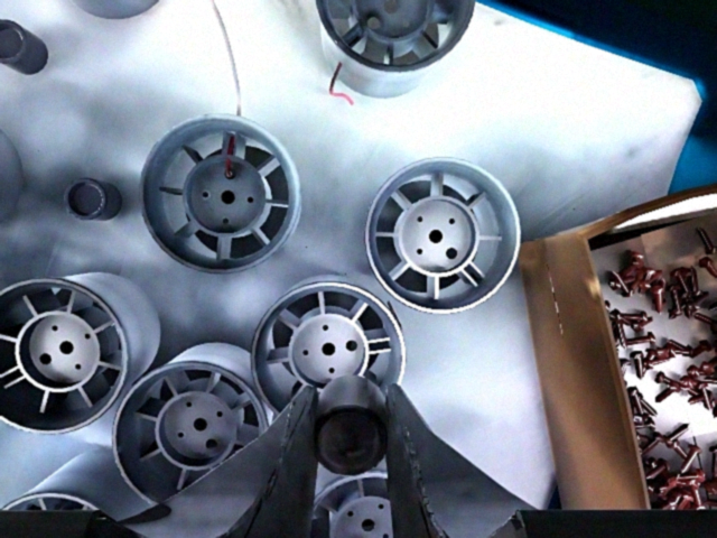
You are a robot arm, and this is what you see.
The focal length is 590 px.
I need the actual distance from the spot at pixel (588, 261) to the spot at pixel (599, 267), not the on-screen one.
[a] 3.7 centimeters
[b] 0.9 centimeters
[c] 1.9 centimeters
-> [a]
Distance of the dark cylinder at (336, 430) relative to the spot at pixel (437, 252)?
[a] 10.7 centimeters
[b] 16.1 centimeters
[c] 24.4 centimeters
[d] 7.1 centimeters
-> [a]
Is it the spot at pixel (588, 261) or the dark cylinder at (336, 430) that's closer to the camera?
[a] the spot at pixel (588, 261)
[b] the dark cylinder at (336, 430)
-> [b]
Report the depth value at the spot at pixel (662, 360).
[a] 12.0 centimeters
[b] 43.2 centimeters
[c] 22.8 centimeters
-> [c]
